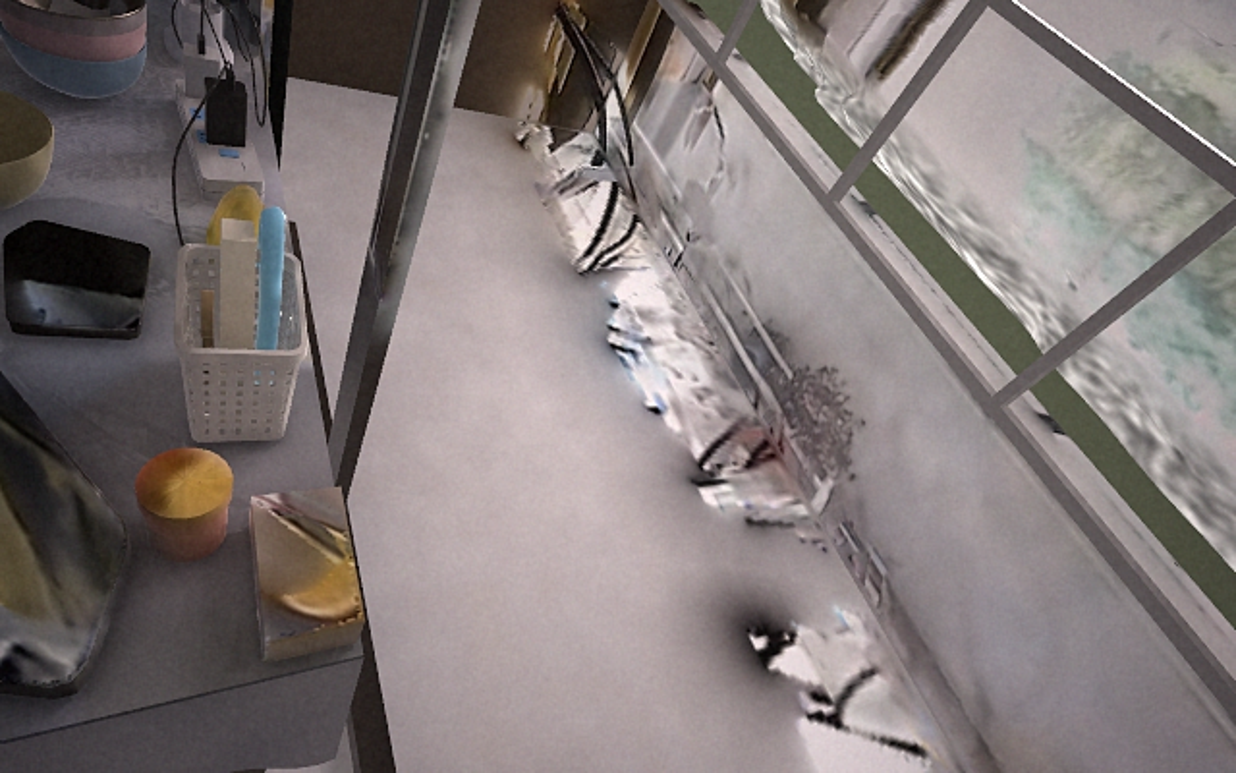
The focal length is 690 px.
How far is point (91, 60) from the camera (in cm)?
69.6
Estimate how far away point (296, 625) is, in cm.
46.0
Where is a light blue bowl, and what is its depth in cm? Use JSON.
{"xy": [128, 70], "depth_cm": 72.9}
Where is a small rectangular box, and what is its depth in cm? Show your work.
Pixel: (302, 623)
Opposite edges: (297, 491), (314, 651)
Apparent span = √((314 − 297)² + (651 − 491)²) = 161 px
Actual span ≈ 11.6 cm
Depth = focal length × actual span / apparent span = 690 × 11.6 / 161 = 49.7 cm
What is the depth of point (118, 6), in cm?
75.0
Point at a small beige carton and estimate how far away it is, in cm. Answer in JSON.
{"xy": [234, 238], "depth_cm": 49.1}
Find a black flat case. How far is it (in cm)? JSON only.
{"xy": [37, 275], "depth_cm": 57.4}
